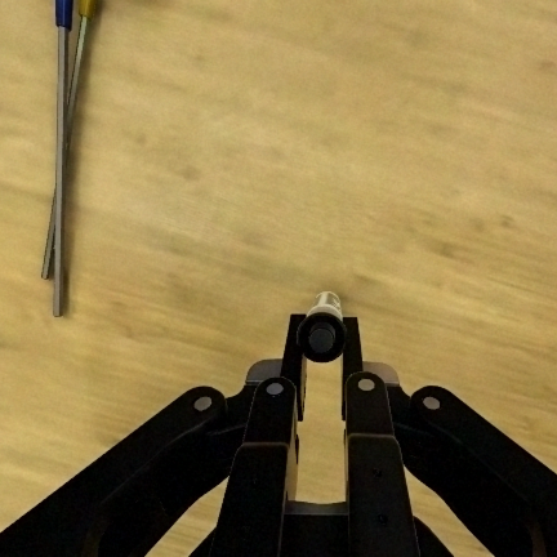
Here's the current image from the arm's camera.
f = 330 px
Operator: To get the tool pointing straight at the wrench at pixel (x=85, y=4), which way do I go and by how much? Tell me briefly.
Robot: Move 16.1 cm to the left and 15.0 cm up.
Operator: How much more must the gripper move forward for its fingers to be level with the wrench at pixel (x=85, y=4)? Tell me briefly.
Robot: 16.5 cm.
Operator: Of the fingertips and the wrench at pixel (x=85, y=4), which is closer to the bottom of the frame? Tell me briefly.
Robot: The fingertips are nearer the bottom of the frame than the wrench at pixel (x=85, y=4).
